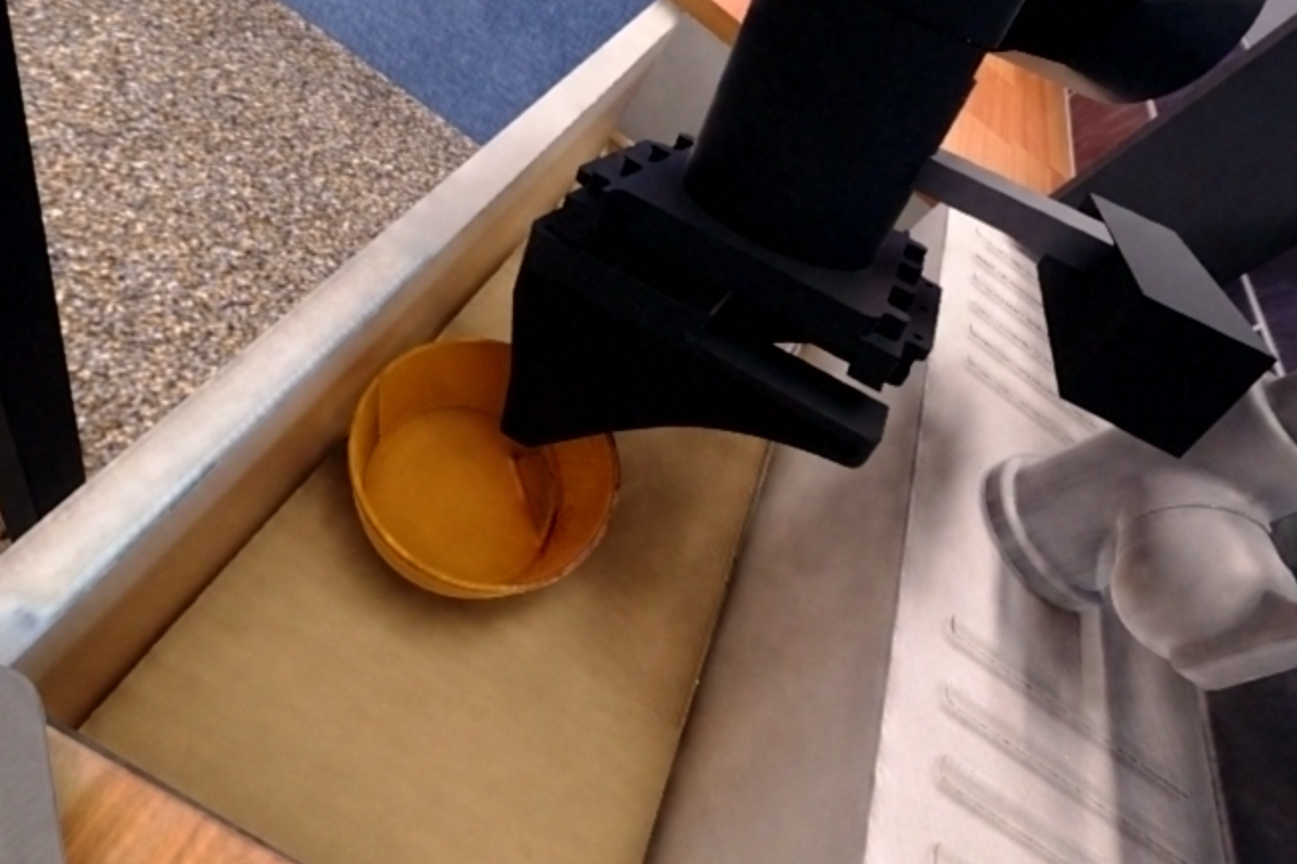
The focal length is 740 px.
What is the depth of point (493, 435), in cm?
25.9
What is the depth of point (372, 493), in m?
0.227
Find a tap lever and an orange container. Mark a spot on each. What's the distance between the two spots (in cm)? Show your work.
Tap lever: pixel (1172, 597), depth ≈ 16.7 cm
Orange container: pixel (505, 517), depth ≈ 24.6 cm
Offset in the image plane ≈ 16.6 cm
Depth offset = 24.6 - 16.7 = 7.9 cm
Total distance = √(offset in the image plane² + depth offset²) = √(16.6² + 7.9²) = 18.4 cm
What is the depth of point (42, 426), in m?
0.400
